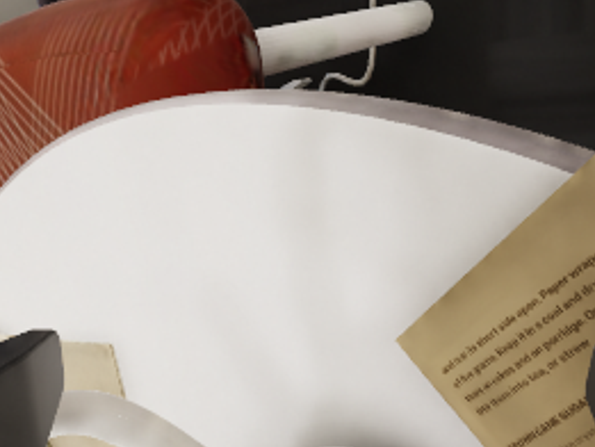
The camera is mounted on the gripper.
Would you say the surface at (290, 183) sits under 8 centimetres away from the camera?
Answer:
No
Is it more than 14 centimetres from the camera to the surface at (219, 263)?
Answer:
Yes
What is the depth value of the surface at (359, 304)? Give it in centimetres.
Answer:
~17.2 centimetres
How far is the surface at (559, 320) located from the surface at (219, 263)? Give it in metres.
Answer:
~0.100 metres
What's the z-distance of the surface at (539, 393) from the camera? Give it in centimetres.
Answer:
~13.8 centimetres
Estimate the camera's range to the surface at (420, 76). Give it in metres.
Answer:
~0.957 metres
